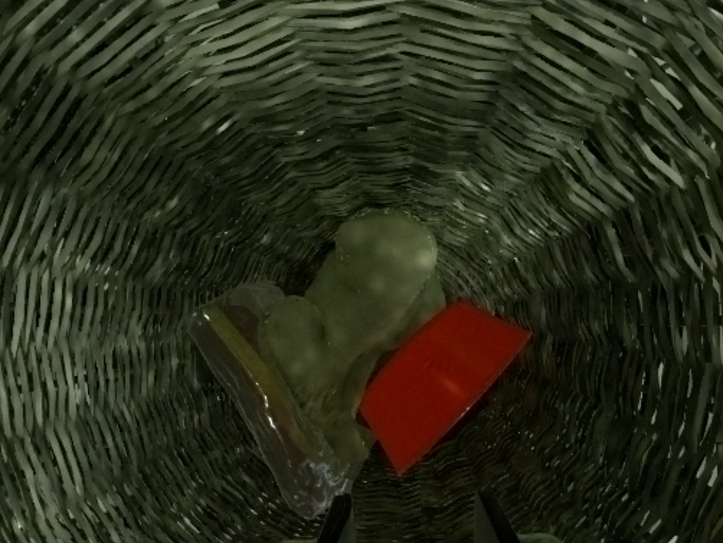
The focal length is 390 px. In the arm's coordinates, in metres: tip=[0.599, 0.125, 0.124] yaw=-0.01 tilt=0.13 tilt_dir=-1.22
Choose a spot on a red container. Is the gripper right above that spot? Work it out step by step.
Red container: pixel (437, 395)
Where the gripper would land: (402, 434)
Error right in the picture ~ 0.016 m
Error up in the picture ~ 0.023 m
Picture right, in the arm's axes = (cos(yaw), sin(yaw)) = (cos(-0.01), sin(-0.01)) = (1.000, -0.010)
Picture up, in the arm's axes = (-sin(yaw), cos(yaw)) = (0.010, 1.000)
Move = error right * picture right + error up * picture up = 0.016 * (1.000, -0.010) + 0.023 * (0.010, 1.000) = (0.016, 0.023) m
New position = tip + move = (0.599, 0.125) + (0.016, 0.023) = (0.615, 0.148) m
Length of the move = sqrt(0.016**2 + 0.023**2) = 0.028 m
Lined up (within 0.02 m)? 0.028 >= 0.02, so no
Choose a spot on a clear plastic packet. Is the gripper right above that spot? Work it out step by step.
Clear plastic packet: pixel (297, 478)
Where the gripper would land: (402, 434)
Error right in the picture ~ -0.058 m
Error up in the picture ~ -0.036 m
Picture right, in the arm's axes = (cos(yaw), sin(yaw)) = (cos(-0.01), sin(-0.01)) = (1.000, -0.010)
Picture up, in the arm's axes = (-sin(yaw), cos(yaw)) = (0.010, 1.000)
Move = error right * picture right + error up * picture up = -0.058 * (1.000, -0.010) + (-0.036) * (0.010, 1.000) = (-0.058, -0.035) m
New position = tip + move = (0.599, 0.125) + (-0.058, -0.035) = (0.541, 0.090) m
Length of the move = sqrt((-0.058)**2 + (-0.035)**2) = 0.068 m
Lined up (within 0.02 m)? 0.068 >= 0.02, so no
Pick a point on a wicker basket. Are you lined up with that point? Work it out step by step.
Wicker basket: pixel (316, 202)
Where the gripper would land: (402, 434)
Error right in the picture ~ -0.049 m
Error up in the picture ~ 0.121 m
Picture right, in the arm's axes = (cos(yaw), sin(yaw)) = (cos(-0.01), sin(-0.01)) = (1.000, -0.010)
Picture up, in the arm's axes = (-sin(yaw), cos(yaw)) = (0.010, 1.000)
Move = error right * picture right + error up * picture up = -0.049 * (1.000, -0.010) + 0.121 * (0.010, 1.000) = (-0.048, 0.121) m
New position = tip + move = (0.599, 0.125) + (-0.048, 0.121) = (0.551, 0.246) m
Length of the move = sqrt((-0.048)**2 + 0.121**2) = 0.130 m
Lined up (within 0.02 m)? 0.130 >= 0.02, so no
